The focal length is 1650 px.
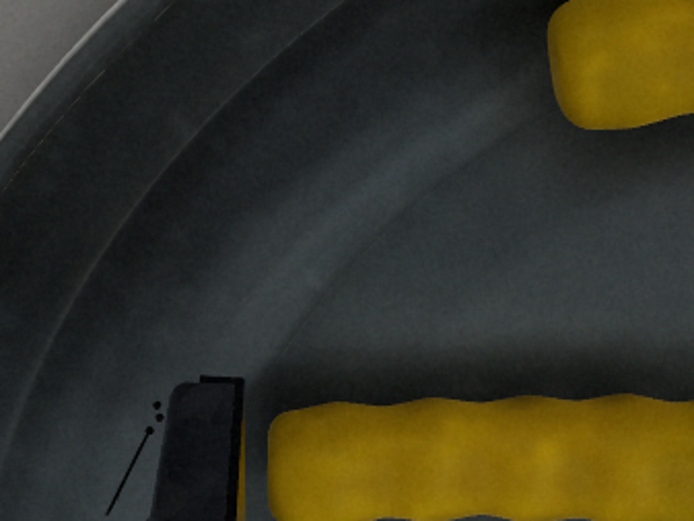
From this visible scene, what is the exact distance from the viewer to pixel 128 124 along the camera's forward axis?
0.525ft

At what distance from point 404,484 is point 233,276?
30 mm

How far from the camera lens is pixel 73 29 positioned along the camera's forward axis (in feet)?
0.597

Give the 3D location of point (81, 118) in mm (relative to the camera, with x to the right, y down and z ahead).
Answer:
(-25, -13, 155)

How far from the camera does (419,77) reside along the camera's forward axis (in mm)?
179

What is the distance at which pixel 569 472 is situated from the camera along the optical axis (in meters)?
0.181

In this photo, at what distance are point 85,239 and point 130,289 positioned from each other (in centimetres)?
1.7

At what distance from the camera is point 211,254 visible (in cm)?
18.4

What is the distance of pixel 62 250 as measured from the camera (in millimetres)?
167

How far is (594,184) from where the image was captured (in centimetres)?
18.4

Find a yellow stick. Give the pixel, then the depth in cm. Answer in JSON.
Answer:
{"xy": [608, 443], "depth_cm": 18.1}

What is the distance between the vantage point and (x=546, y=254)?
0.186 m

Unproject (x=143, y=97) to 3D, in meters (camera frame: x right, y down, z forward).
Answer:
(-0.020, -0.016, 0.159)
